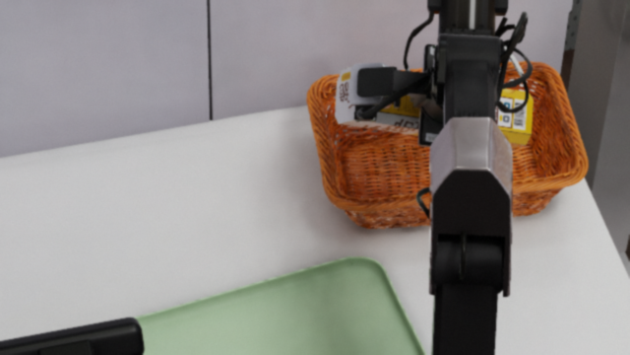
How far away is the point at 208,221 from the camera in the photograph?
89.49 inches

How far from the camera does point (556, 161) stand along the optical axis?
2276mm

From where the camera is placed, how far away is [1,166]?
91.38 inches

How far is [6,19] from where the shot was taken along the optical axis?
2169 mm

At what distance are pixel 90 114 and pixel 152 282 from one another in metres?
0.225

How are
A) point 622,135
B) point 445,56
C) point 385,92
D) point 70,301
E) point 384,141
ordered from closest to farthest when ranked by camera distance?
point 445,56
point 385,92
point 70,301
point 384,141
point 622,135

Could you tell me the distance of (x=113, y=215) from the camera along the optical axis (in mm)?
2276

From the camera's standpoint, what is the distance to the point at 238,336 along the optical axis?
2161 millimetres

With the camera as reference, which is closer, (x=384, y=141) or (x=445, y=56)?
(x=445, y=56)

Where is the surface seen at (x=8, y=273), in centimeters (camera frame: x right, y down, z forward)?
(-33.7, 10.5, 221.8)

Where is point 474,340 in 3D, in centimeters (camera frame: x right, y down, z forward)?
(14.7, 15.0, 185.5)

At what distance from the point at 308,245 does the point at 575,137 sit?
1.051 feet

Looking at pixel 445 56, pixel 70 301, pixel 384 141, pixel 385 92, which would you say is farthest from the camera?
pixel 384 141

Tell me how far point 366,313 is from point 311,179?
8.02 inches

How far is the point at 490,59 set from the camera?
6.217 feet

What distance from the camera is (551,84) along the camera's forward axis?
2299mm

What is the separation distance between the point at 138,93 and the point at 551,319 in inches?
21.07

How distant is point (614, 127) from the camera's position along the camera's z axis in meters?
2.939

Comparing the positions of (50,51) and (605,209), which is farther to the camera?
(605,209)

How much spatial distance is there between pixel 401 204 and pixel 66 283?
1.236 ft

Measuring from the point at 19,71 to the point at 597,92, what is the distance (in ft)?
3.340

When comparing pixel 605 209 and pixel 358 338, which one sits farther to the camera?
pixel 605 209

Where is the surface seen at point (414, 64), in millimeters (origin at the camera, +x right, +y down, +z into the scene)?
(118, -133, 2388)
